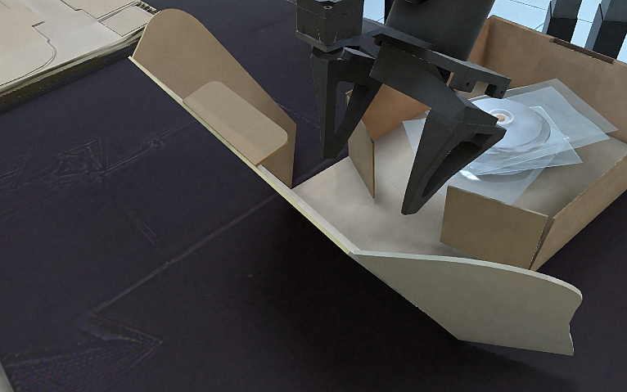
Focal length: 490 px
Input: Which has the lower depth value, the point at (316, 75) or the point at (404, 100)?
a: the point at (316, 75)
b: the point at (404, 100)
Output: a
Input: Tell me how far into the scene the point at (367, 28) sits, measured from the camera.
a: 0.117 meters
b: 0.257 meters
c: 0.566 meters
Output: b
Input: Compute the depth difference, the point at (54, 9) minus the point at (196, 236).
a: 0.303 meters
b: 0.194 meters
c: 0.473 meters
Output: a
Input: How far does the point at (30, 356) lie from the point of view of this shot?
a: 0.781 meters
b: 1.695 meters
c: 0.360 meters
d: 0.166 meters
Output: c
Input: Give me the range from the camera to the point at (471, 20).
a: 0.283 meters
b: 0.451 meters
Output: a
